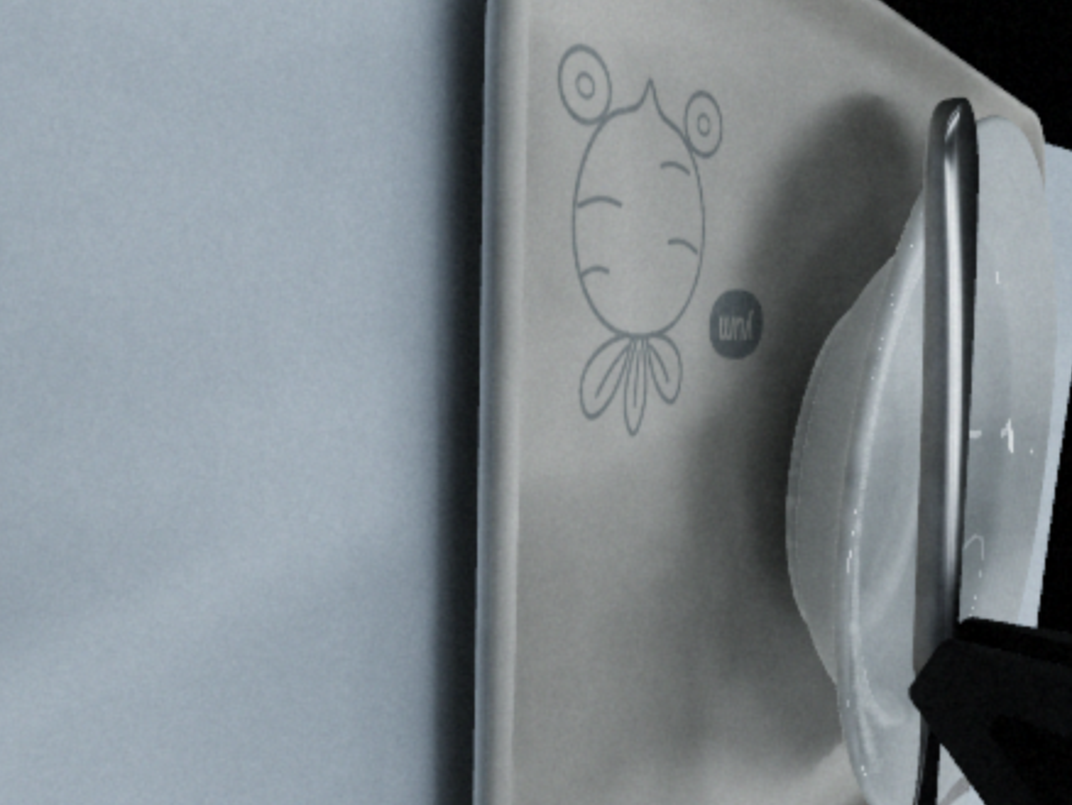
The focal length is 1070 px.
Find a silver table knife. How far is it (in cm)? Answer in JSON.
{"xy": [960, 199], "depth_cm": 17.0}
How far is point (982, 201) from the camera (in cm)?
31.1
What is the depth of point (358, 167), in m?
0.168
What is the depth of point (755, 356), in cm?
27.9
